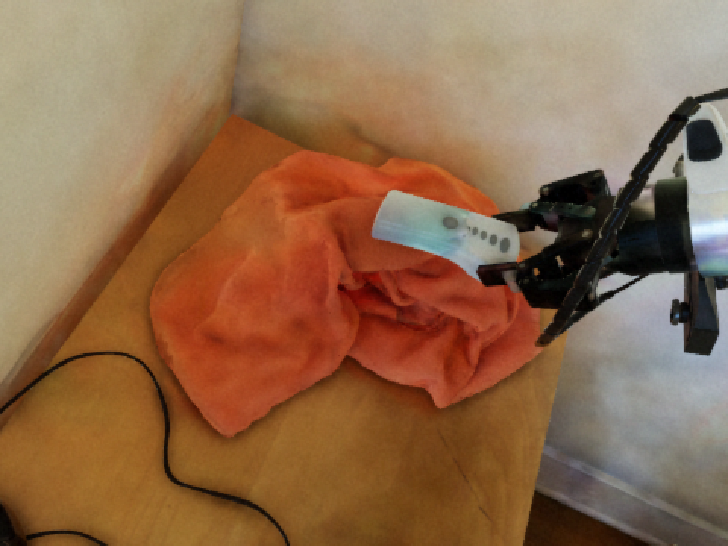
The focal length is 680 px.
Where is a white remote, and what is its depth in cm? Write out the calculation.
Location: (396, 222)
Opposite edges: (440, 256), (456, 208)
Size in pixels = sqrt((456 - 440)^2 + (256 - 208)^2) = 51 px
Actual size ≈ 4.6 cm
Depth = focal length * actual size / size in pixels = 680 * 4.6 / 51 = 61.3 cm
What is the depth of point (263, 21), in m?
0.796
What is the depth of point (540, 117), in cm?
77.4
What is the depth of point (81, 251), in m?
0.640
